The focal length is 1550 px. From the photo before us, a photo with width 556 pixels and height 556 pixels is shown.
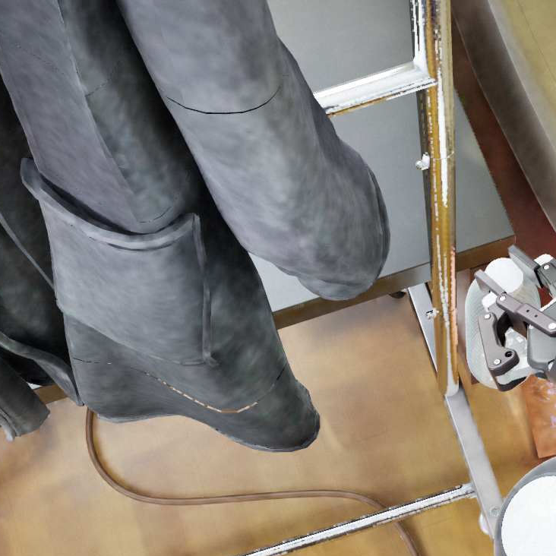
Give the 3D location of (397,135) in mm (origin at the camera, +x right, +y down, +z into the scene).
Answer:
(117, -140, 1522)

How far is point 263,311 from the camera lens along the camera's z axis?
1017mm

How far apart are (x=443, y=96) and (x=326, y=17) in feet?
1.667

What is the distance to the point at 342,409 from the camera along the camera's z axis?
6.233 ft

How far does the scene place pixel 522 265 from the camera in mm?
1183

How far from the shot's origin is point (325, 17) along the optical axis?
157.9cm

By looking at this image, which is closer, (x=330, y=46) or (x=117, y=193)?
(x=117, y=193)

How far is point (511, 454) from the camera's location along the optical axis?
6.085 feet

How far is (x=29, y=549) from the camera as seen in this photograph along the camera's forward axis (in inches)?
74.19

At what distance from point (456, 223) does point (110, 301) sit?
2.032ft

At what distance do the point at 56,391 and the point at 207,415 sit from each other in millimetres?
390

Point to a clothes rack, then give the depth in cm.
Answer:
(425,22), 99.9 cm

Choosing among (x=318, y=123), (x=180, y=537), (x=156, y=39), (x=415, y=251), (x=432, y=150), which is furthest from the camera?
(x=180, y=537)

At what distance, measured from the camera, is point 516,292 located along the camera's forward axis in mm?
1197

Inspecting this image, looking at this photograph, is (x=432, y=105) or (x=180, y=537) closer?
(x=432, y=105)

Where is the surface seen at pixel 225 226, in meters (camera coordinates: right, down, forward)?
(-0.031, -0.030, 0.923)

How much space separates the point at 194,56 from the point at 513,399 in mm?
1252

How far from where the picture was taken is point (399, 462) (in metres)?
1.868
